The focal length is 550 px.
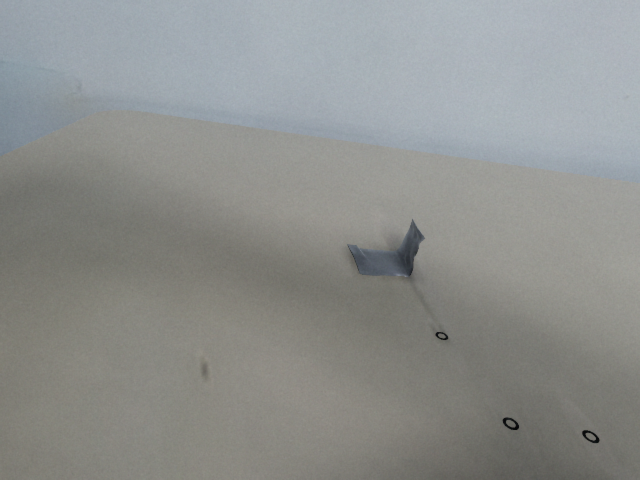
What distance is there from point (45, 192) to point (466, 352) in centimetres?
27.9

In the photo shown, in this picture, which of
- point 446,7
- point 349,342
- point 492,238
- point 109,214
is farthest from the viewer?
point 446,7

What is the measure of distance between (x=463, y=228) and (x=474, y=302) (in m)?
0.114

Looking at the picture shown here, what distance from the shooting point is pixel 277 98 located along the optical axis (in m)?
0.648

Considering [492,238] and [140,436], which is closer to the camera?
[140,436]

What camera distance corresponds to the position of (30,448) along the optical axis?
0.170 metres

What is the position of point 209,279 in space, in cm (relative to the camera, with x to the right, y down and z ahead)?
(-5.7, 2.0, 28.2)

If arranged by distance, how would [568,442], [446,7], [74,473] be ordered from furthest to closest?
[446,7] → [568,442] → [74,473]

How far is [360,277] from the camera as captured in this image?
1.010 feet

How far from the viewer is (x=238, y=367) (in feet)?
0.723

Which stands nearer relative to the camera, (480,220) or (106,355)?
(106,355)

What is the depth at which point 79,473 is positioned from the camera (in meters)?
0.164

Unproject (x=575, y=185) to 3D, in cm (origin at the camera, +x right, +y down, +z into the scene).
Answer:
(26.2, -5.6, 56.4)

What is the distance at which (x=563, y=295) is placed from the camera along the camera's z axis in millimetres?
322

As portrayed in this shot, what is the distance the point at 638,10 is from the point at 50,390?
0.671 m

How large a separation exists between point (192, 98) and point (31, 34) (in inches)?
7.57

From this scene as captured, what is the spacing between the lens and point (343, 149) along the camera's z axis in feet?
1.865

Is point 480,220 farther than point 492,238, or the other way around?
point 480,220

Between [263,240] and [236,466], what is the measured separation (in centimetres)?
17.6

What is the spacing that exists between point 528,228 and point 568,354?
176mm

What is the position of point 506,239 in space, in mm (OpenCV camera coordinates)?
(134, 0, 394)

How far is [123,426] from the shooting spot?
0.184 meters

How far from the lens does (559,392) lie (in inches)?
9.24
